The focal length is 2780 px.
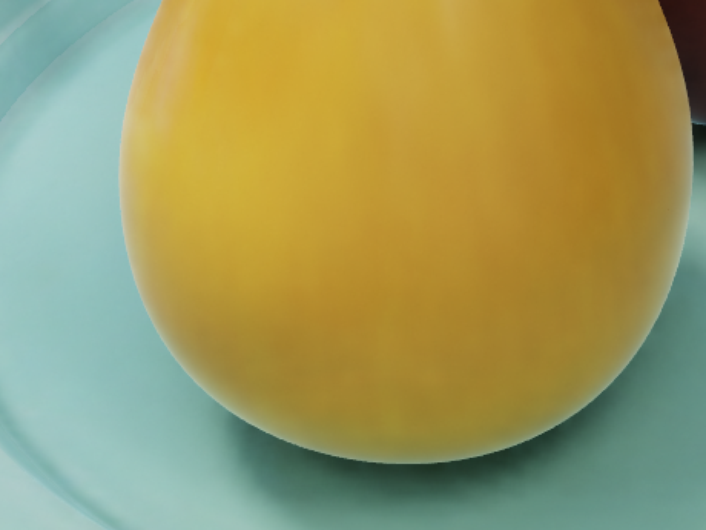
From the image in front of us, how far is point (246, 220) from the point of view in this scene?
0.990ft

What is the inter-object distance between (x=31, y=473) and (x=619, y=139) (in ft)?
0.266

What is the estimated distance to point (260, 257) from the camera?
0.302 m

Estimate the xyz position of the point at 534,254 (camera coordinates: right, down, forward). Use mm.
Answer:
(19, -1, 299)

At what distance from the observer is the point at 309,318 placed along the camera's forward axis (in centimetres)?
30.1

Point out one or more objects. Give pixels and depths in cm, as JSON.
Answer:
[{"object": "yellow pear", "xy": [470, 51], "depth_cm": 29.6}]

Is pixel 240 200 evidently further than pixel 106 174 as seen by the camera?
No

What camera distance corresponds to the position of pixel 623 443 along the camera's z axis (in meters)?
0.335

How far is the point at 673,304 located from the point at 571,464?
3.4 centimetres

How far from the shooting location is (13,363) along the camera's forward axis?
0.355 m

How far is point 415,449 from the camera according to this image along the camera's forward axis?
313 mm

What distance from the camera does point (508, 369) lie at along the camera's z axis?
304 millimetres

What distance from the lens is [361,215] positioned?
29.7 cm

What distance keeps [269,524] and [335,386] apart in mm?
29

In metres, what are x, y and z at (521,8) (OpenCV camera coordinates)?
(0.018, -0.027, 0.299)

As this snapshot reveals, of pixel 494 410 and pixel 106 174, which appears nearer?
pixel 494 410

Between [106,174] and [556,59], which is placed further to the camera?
[106,174]

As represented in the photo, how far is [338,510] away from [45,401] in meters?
0.044
